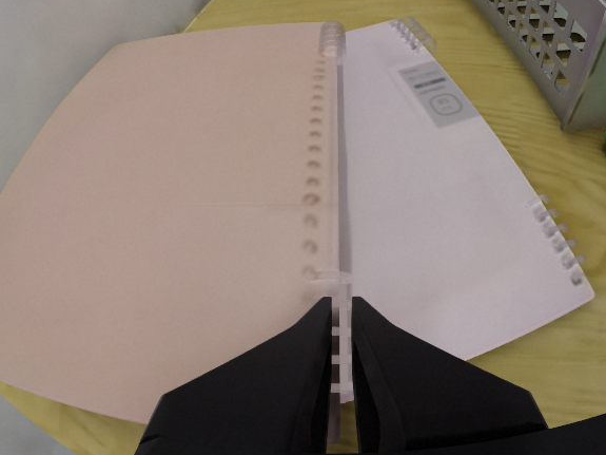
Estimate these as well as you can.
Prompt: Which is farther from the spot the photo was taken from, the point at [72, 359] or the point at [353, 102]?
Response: point at [353, 102]

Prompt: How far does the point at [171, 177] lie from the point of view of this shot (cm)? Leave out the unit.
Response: 15.3

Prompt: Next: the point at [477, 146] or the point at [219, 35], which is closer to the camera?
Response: point at [477, 146]

